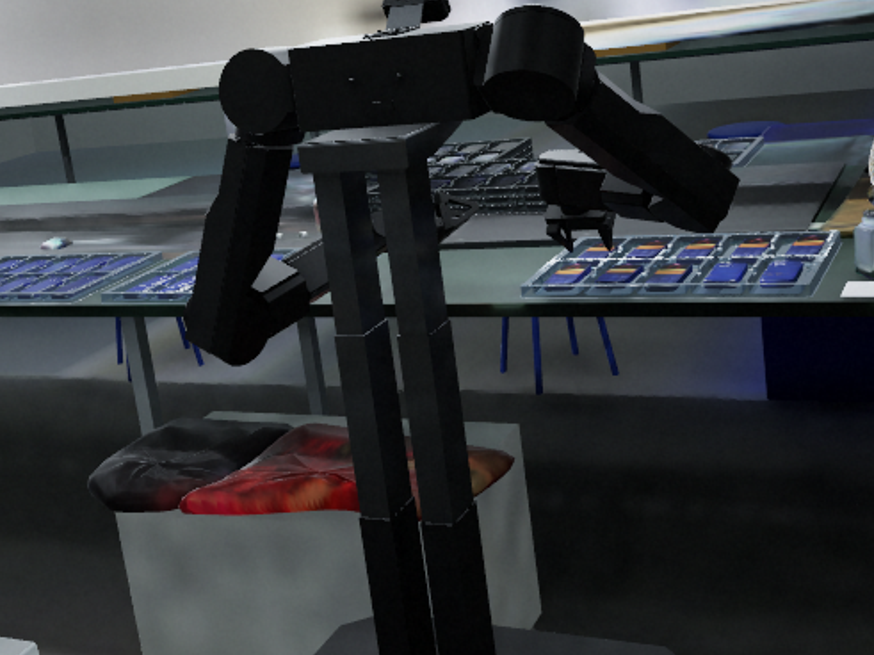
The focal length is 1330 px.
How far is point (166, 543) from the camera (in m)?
2.597
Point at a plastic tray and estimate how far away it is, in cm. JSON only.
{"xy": [696, 283], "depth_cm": 211.8}
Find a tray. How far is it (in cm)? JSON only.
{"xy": [91, 289], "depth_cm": 276.2}
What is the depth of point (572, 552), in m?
2.928
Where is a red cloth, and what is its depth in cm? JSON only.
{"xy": [326, 467], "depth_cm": 240.2}
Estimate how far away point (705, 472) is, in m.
3.232
